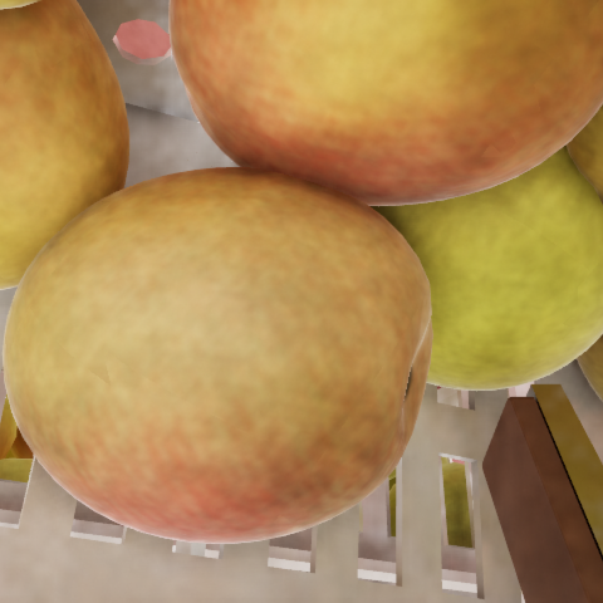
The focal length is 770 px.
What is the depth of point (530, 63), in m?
0.081
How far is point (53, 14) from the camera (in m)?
0.098
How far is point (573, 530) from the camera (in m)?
0.082
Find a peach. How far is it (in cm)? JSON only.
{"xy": [235, 320], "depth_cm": 8.6}
